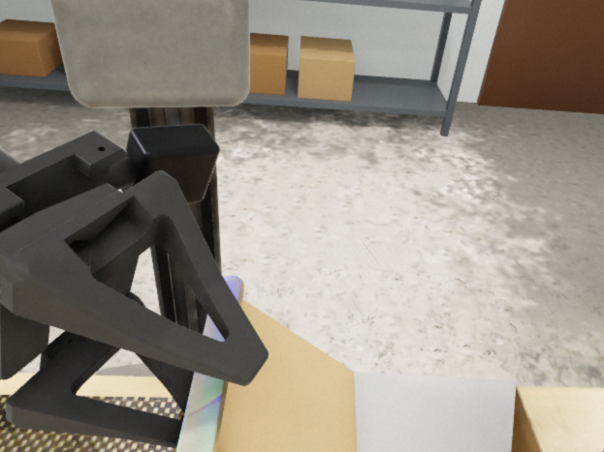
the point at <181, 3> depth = 434 mm
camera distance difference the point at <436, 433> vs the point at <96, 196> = 95 mm
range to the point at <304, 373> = 260 mm
